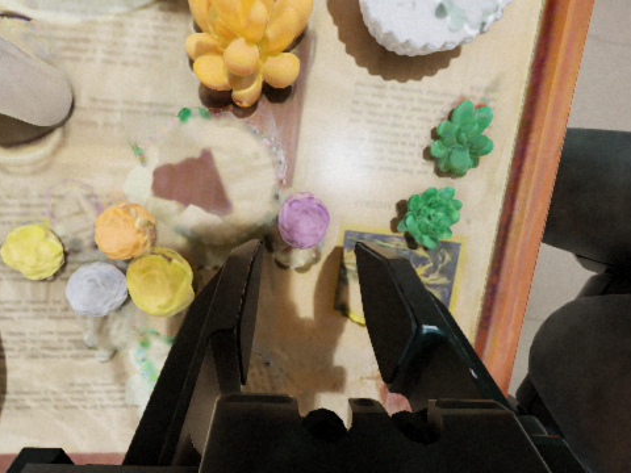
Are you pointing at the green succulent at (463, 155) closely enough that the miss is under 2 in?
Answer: No
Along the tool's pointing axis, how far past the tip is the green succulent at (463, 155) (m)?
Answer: 0.032
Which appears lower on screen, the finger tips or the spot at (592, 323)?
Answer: The spot at (592, 323)
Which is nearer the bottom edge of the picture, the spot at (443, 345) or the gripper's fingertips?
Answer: The spot at (443, 345)
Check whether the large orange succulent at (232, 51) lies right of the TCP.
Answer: No
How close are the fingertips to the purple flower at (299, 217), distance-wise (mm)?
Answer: 16
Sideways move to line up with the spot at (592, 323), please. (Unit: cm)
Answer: right by 19.9
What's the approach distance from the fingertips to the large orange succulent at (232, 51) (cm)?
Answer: 3.5
